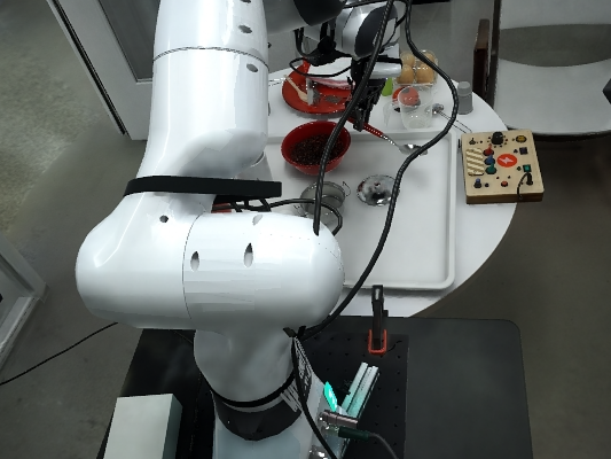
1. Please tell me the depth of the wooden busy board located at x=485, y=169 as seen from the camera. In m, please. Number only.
1.2
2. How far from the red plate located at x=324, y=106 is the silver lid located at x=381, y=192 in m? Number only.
0.4
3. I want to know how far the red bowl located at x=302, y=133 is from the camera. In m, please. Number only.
1.4
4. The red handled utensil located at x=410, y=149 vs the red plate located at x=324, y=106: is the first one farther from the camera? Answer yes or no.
no
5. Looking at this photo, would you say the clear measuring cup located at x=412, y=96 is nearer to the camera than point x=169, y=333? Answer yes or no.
no
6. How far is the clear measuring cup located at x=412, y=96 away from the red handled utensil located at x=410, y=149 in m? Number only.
0.2
